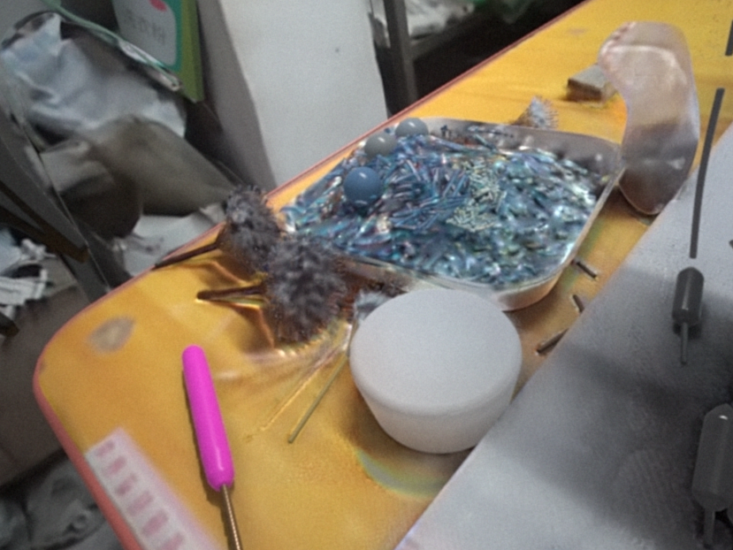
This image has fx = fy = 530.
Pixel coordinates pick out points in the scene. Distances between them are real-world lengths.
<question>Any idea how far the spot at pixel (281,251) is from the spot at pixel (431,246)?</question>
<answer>62 millimetres</answer>
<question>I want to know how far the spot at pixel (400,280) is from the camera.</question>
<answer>220 millimetres</answer>
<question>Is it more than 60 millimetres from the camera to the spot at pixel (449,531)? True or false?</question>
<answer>True</answer>
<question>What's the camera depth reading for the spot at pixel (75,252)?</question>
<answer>171 millimetres</answer>
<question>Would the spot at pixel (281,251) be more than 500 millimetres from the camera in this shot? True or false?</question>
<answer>False</answer>
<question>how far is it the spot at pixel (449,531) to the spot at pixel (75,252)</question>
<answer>141 millimetres</answer>
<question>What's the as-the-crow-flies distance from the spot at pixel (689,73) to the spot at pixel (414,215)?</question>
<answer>135 millimetres</answer>
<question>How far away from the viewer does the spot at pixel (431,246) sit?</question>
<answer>217 millimetres</answer>
